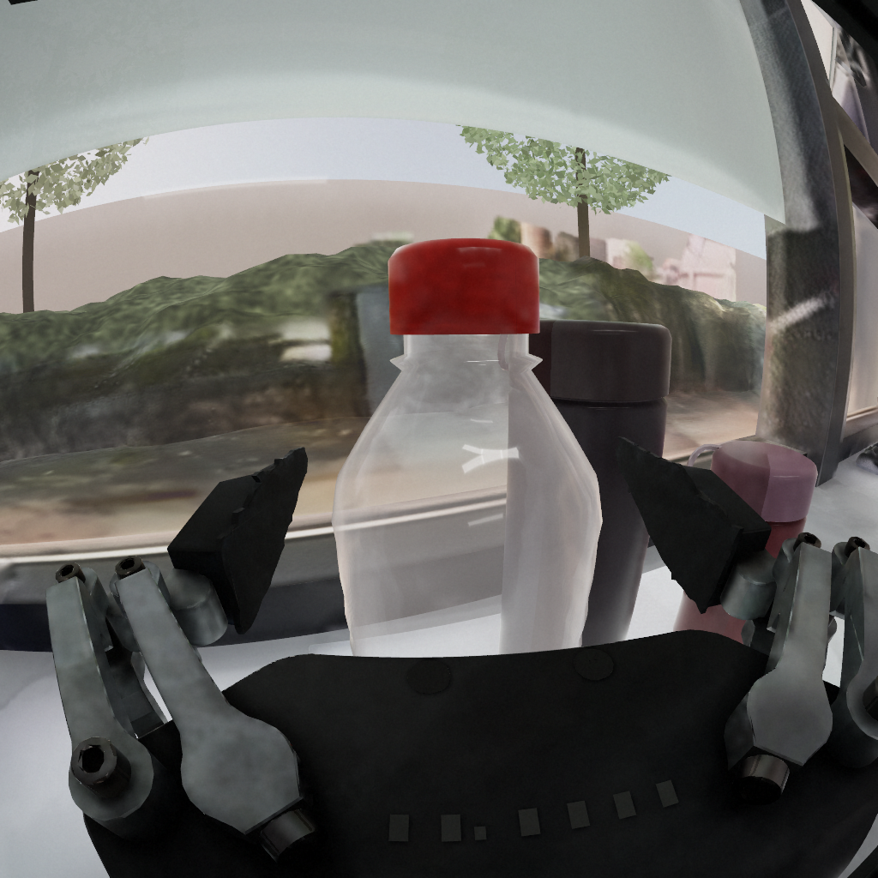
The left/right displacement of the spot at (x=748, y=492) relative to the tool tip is 15.4 cm right.
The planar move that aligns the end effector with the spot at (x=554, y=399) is 3.6 cm right and 0.5 cm up.
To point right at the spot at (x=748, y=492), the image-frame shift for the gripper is down.
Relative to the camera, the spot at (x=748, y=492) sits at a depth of 18.5 cm.
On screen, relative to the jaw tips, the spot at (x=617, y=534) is lower.
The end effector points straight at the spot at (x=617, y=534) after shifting 6.4 cm right and 4.5 cm down.
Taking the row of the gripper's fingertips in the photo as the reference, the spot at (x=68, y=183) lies above it.
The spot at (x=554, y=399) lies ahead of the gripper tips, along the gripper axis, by 2.5 cm.
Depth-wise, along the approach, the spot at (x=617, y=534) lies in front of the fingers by 0.8 cm.
